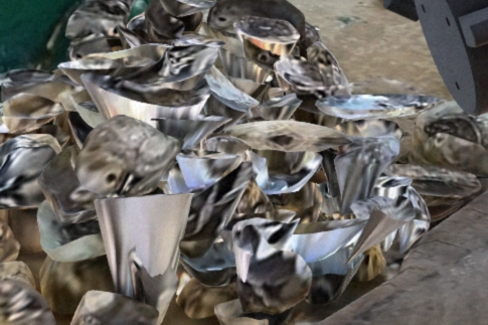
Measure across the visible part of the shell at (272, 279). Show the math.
True span ~ 4.6 cm
Endpoints: (269, 220), (275, 314)
Apparent span = sqrt((275 - 269)**2 + (314 - 220)**2) = 94 px
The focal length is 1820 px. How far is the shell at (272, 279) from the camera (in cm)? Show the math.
Distance = focal length * true span / apparent span = 1820 * 4.6 / 94 = 89.1 cm
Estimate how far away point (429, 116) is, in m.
1.074
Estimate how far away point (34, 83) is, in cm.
107.1
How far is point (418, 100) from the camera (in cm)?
104.3
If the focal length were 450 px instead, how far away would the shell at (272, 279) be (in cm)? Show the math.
Distance = focal length * true span / apparent span = 450 * 4.6 / 94 = 22.0 cm
